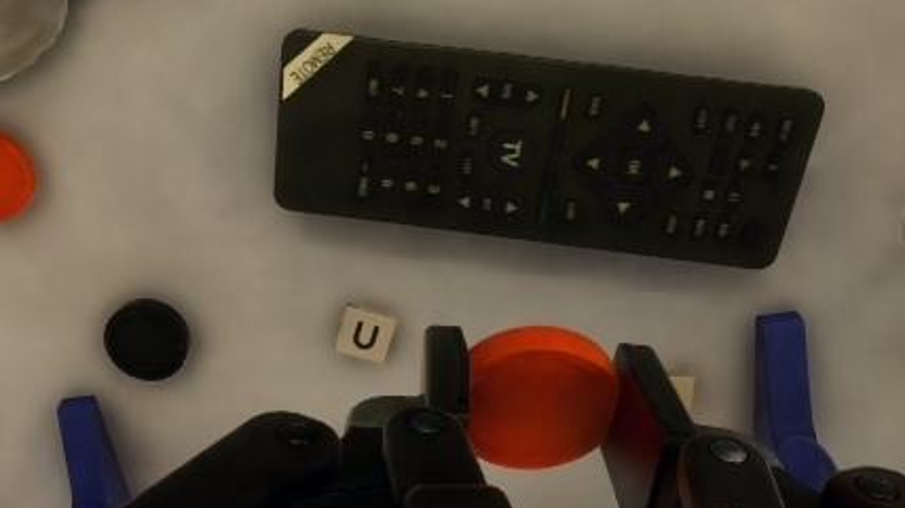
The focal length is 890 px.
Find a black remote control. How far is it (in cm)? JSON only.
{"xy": [398, 134], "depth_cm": 26.9}
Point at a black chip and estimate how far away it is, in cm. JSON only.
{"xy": [136, 327], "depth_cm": 32.8}
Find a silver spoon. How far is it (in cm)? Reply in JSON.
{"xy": [3, 11], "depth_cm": 28.5}
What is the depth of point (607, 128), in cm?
26.4
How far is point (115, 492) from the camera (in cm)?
35.4
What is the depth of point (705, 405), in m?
0.332
